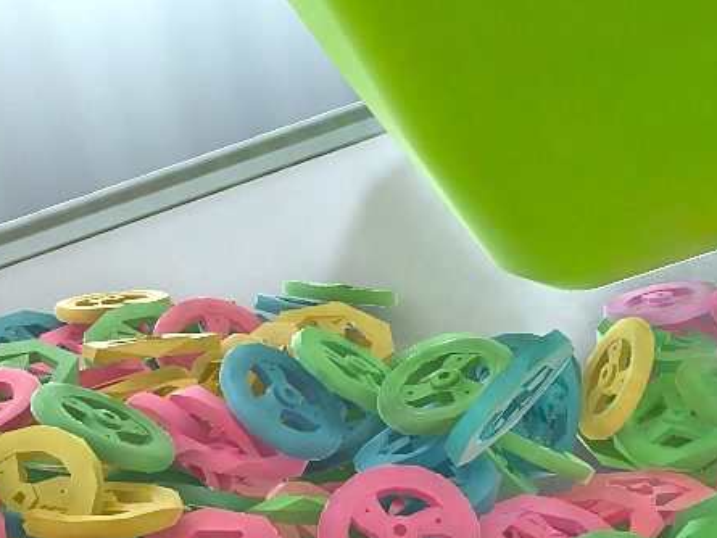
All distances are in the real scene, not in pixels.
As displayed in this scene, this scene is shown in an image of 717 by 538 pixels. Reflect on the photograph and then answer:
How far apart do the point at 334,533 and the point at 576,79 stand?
0.365 ft

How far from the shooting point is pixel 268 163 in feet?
1.60

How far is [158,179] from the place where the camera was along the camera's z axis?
479mm

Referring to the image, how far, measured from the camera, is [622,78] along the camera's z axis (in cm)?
33.3

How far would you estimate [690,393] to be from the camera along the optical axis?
347 mm

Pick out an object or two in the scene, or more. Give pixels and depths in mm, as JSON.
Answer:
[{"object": "green wheel", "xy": [49, 408], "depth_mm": 298}]

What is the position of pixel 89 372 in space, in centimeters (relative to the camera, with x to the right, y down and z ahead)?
(-5.9, 2.3, 34.1)

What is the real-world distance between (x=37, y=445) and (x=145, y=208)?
0.628 feet

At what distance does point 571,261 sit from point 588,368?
26mm

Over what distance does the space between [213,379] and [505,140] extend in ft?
0.30

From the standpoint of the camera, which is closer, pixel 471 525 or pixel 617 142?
pixel 471 525

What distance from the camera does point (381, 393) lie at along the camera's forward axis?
32.3cm

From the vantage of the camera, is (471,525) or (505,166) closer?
(471,525)

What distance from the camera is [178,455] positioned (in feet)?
1.03

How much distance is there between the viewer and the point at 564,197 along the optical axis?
354 millimetres

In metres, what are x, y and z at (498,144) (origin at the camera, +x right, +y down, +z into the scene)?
(0.031, -0.027, 0.335)

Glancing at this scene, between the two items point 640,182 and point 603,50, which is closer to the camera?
point 603,50

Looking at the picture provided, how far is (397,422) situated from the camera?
0.31 metres
